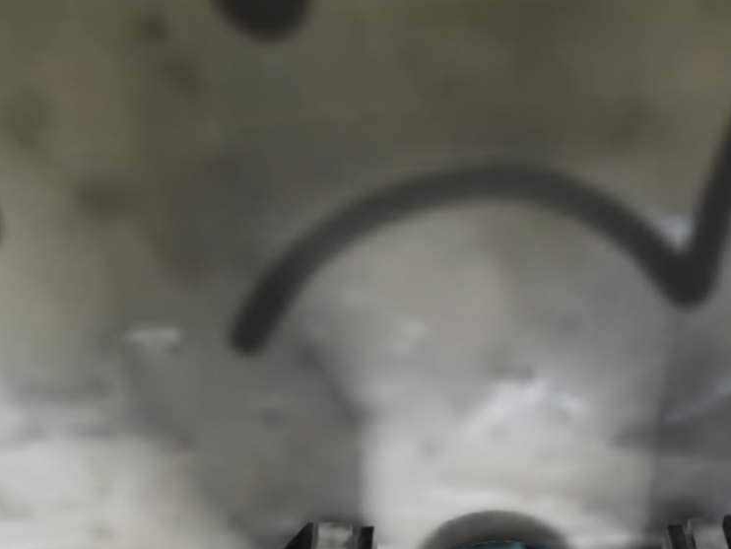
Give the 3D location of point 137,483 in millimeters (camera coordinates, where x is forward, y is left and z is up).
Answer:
(118, 22, -20)

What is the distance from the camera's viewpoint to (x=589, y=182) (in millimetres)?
99

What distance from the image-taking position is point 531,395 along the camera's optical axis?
4.33 inches

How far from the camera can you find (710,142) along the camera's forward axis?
9.6 cm

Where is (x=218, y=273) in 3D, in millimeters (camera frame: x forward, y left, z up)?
(105, 12, 0)

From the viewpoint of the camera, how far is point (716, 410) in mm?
110

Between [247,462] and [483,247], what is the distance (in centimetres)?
3.2

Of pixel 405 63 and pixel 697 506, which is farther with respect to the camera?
pixel 697 506

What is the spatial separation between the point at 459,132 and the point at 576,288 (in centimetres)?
1.8

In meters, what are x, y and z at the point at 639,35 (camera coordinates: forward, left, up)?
(0.092, -0.021, 0.018)

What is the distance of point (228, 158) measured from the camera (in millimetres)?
100

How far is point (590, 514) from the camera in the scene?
4.61 inches

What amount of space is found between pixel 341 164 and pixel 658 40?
27 millimetres

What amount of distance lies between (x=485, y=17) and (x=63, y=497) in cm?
6.2

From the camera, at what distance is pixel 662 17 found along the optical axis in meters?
0.09

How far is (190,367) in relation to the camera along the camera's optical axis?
11.1 cm

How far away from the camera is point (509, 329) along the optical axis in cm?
10.6

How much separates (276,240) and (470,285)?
0.055 ft

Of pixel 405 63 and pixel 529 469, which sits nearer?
pixel 405 63
